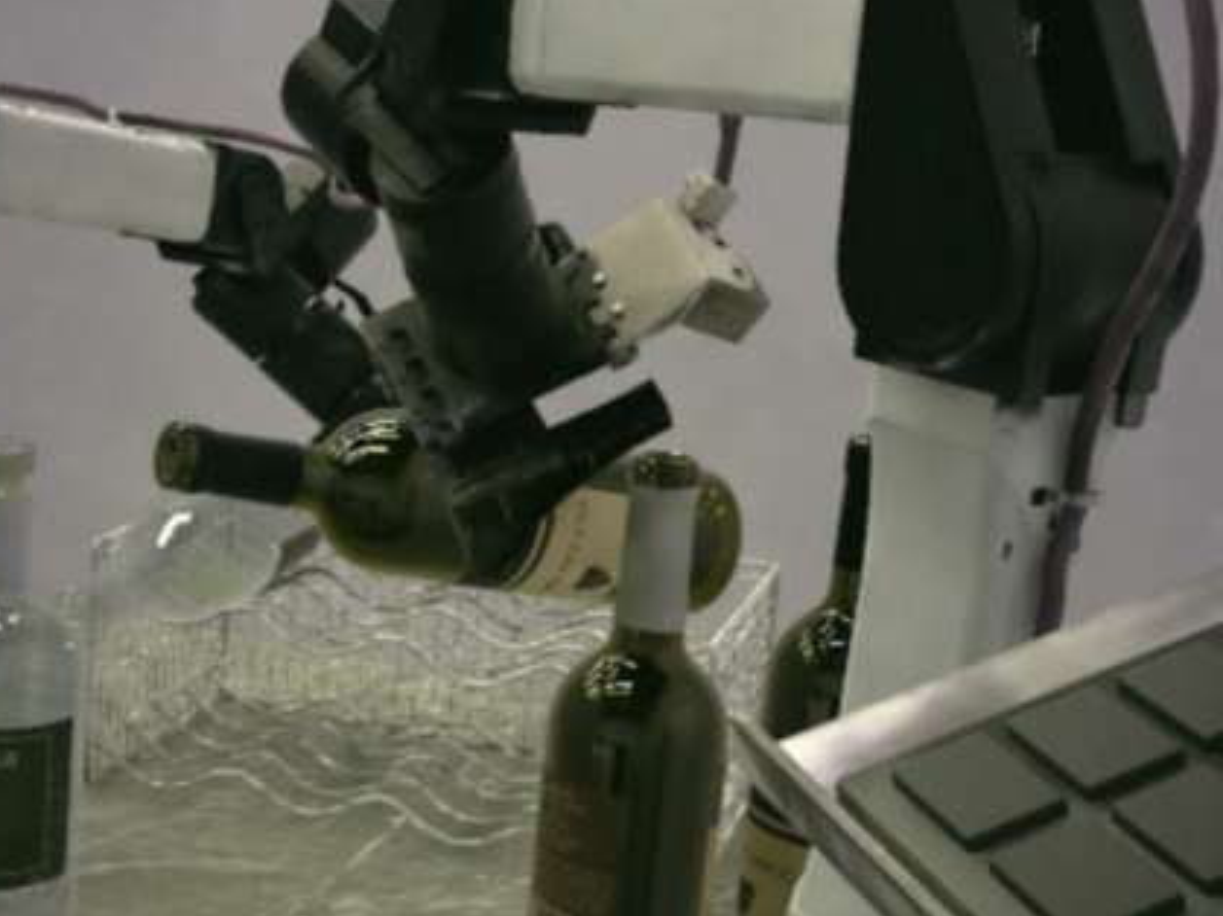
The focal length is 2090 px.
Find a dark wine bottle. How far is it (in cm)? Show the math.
Location: (643, 689)
Opposite edges: (560, 682), (723, 698)
Size in the image = √((723 - 560)² + (698 - 682)²) = 164 px
True size ≈ 6.6 cm
Distance from the camera = focal length · true size / size in the image = 2090 · 6.6 / 164 = 84.1 cm
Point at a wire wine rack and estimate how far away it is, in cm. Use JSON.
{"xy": [342, 794], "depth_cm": 124.0}
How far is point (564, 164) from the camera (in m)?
1.455
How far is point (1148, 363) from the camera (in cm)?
61.0
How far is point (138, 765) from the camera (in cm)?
128.0
